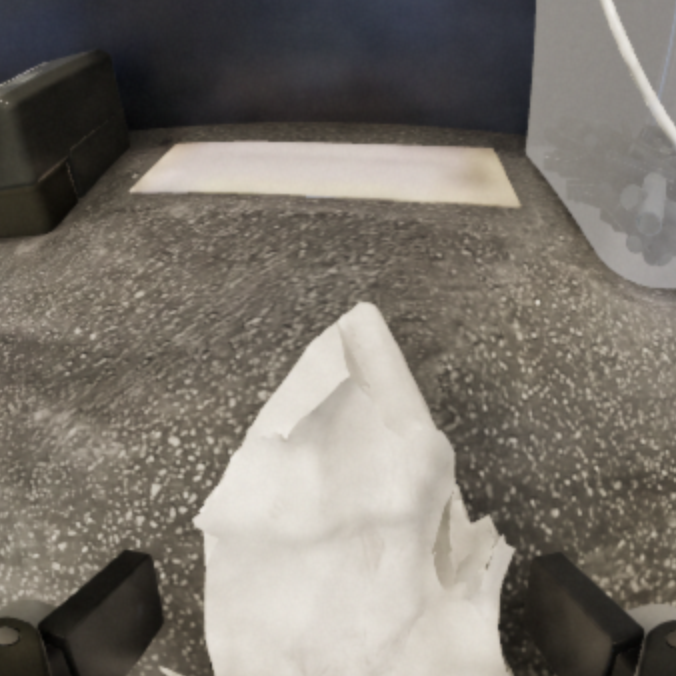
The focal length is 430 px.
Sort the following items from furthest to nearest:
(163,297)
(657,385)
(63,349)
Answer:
1. (163,297)
2. (63,349)
3. (657,385)

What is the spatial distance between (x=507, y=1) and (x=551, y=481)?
0.35 meters

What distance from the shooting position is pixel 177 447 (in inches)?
5.59

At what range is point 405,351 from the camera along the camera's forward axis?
171mm

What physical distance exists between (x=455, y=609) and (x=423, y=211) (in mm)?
215

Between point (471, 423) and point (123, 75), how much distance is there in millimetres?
422

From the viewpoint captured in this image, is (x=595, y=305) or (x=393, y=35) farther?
(x=393, y=35)

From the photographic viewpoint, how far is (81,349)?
17.2 cm

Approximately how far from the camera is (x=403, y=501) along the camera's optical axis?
0.07m

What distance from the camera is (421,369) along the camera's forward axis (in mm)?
165

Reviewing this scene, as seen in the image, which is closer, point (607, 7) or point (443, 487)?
point (443, 487)

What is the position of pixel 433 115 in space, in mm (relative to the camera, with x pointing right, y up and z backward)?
(85, 197, -339)

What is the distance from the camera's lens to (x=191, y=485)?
0.434 feet

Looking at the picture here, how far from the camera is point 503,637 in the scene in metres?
0.10

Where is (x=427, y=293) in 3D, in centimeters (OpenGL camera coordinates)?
(4.1, 2.0, -19.5)

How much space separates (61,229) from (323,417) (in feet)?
0.89

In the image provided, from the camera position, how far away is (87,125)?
0.852 ft

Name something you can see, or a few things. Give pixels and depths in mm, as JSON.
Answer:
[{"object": "black pencil sharpener", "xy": [7, 137], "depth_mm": 186}, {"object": "white crumpled paper", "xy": [323, 507], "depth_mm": 63}, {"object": "flat strip", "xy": [461, 171], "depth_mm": 278}]
